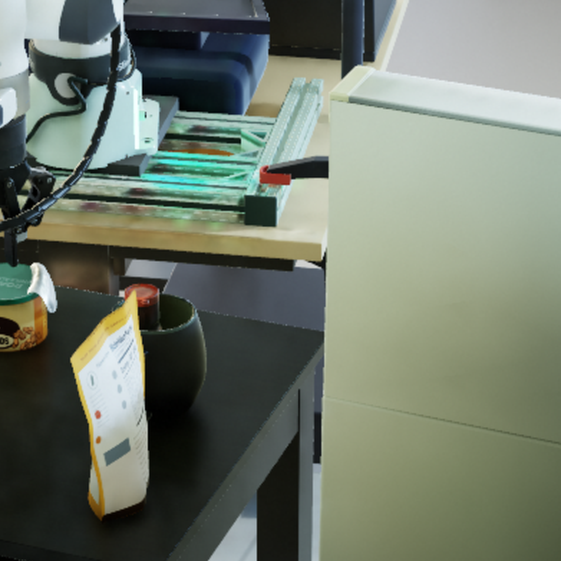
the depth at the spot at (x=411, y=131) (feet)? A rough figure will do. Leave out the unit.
7

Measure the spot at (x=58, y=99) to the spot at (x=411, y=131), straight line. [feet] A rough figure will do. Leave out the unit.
3

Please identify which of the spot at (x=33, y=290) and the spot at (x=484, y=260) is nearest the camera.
spot at (x=484, y=260)

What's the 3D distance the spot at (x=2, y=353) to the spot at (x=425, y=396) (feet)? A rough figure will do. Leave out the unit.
2

